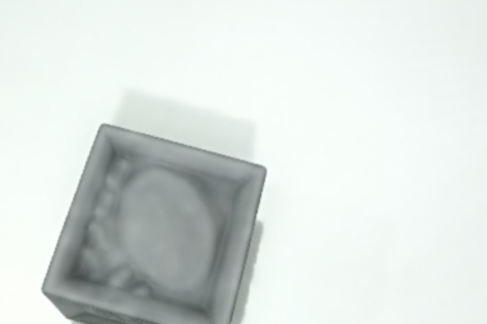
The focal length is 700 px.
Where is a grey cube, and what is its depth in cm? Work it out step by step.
Position in the image: (187, 243)
Edges: (66, 215), (244, 264)
Span in pixels = √((244 − 66)² + (264 − 215)²) = 185 px
True span ≈ 5.4 cm
Depth = focal length × true span ÷ span in pixels = 700 × 5.4 ÷ 185 = 20.4 cm
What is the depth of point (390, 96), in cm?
29.2
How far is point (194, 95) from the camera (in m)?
0.284
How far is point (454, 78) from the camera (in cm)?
29.9
